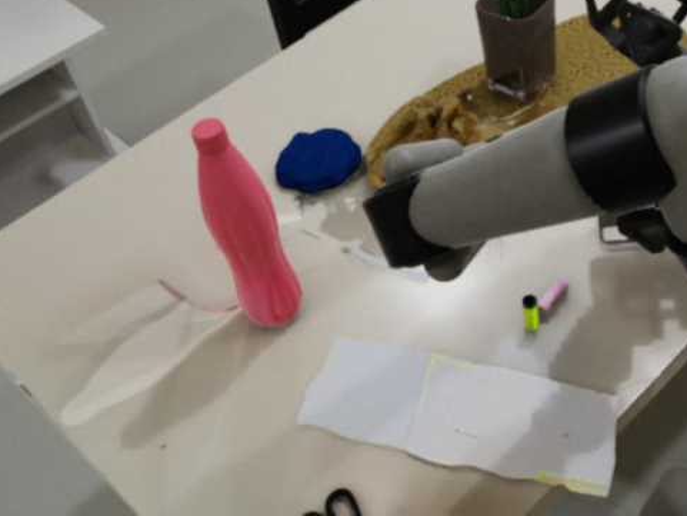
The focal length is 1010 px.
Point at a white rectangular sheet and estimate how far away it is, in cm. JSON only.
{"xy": [396, 409], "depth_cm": 115.4}
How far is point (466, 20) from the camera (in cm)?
168.5
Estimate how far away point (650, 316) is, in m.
1.213
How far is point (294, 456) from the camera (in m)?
1.127
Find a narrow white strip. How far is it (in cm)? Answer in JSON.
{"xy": [416, 273], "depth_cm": 129.7}
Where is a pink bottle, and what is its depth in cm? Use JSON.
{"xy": [227, 200], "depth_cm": 110.4}
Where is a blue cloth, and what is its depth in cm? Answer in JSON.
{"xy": [300, 163], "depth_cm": 142.6}
